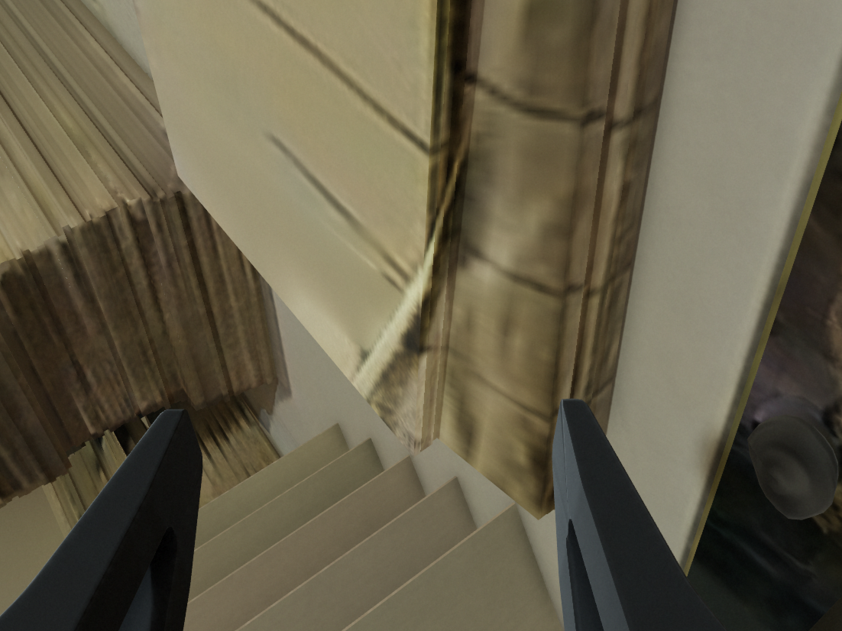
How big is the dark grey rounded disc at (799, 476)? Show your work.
Actual size ≈ 10.0 cm
Edge pixels: (779, 415), (813, 516)
Size in the image = sqrt((813 - 779)^2 + (516 - 415)^2) = 107 px
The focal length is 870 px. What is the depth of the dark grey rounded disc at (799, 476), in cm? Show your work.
Distance from the camera = focal length * actual size / size in the image = 870 * 10.0 / 107 = 81.3 cm
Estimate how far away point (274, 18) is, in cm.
25.5
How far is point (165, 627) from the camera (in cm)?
11.2
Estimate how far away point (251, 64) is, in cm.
28.6
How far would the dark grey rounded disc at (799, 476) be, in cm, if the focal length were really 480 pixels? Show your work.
Distance from the camera = focal length * actual size / size in the image = 480 * 10.0 / 107 = 44.9 cm
